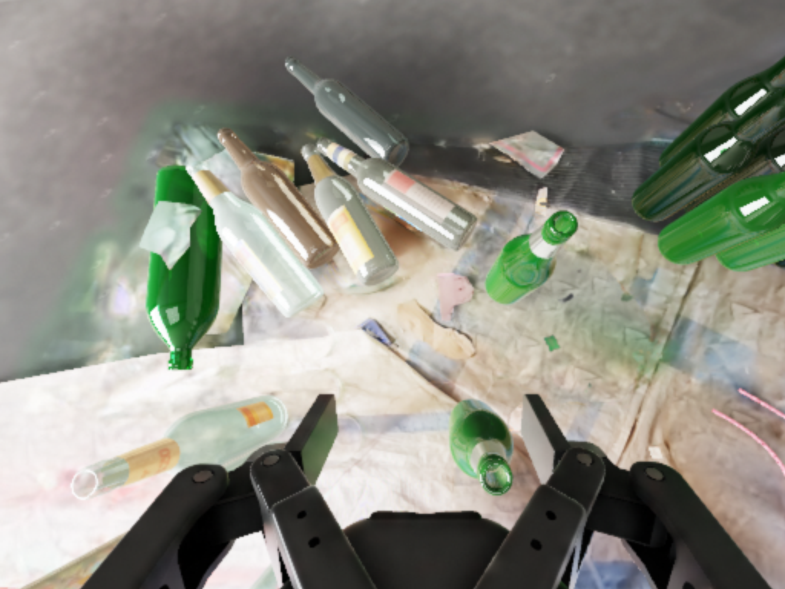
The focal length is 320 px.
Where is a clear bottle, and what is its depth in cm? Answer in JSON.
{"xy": [261, 247], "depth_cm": 46.2}
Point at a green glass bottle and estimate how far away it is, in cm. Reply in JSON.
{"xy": [505, 276], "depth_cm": 39.9}
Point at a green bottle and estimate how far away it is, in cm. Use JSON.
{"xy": [180, 230], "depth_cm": 44.1}
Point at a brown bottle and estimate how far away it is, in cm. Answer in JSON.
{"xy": [293, 224], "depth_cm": 48.6}
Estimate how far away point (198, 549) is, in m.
0.094
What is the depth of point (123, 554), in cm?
7.2
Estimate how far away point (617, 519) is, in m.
0.096
